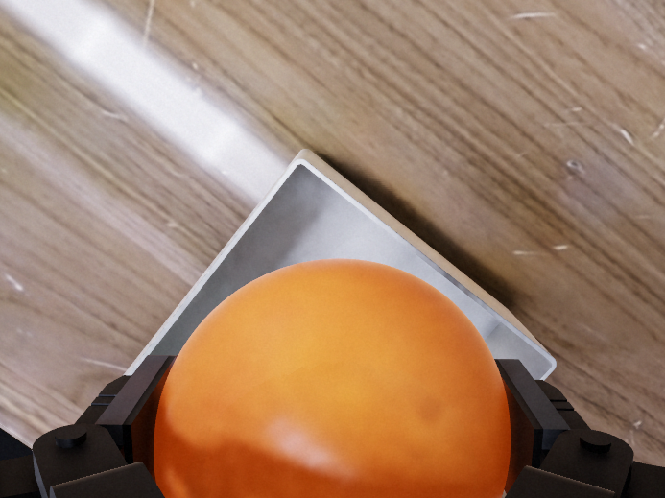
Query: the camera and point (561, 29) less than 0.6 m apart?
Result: yes
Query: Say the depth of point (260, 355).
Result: 0.113 m from the camera.
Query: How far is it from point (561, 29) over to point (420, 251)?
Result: roughly 0.118 m
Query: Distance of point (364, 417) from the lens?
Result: It's 0.106 m away.
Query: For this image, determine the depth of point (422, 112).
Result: Looks like 0.263 m.
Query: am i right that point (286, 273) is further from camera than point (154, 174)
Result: no
